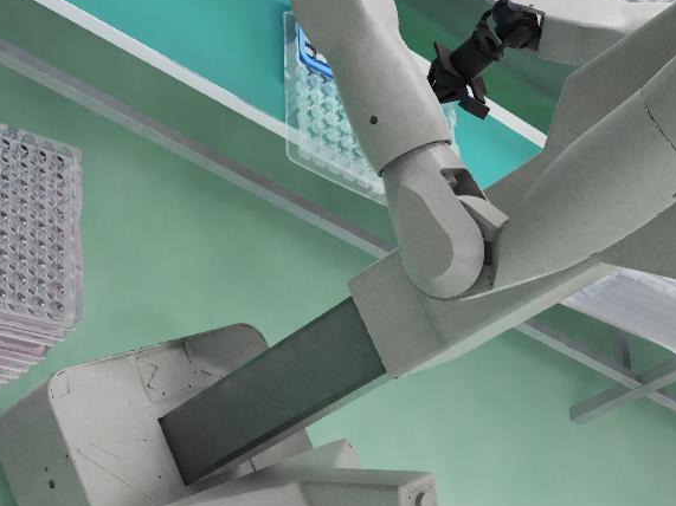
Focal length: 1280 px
Prompt: Taking depth into account, what's the distance between pixel column 14, row 425 and pixel column 675, row 115?
1: 2.5 meters
2: 1.3 meters
3: 4.7 meters
Response: 2

Prompt: Taking depth into account, what's the distance between pixel column 142, row 23 and pixel column 368, row 63?
1: 1.9 meters
2: 1.0 meters
3: 0.6 meters
Response: 3

Prompt: Taking depth into account, what's the distance between pixel column 217, row 351 and pixel column 598, row 7?
1: 0.4 meters
2: 0.9 meters
3: 0.2 meters
4: 1.9 meters
Response: 2

Prompt: Quick one: depth of pixel column 675, row 115?
1: 0.3 meters
2: 2.7 meters
3: 0.6 meters
4: 1.2 meters
Response: 4

Prompt: Farther one, pixel column 619, row 148 or pixel column 598, row 7?
1: pixel column 598, row 7
2: pixel column 619, row 148
Response: 1

Prompt: How far away from the viewer does pixel column 142, row 23 sit?
1: 1.9 meters
2: 2.7 meters
3: 1.3 meters
Response: 1

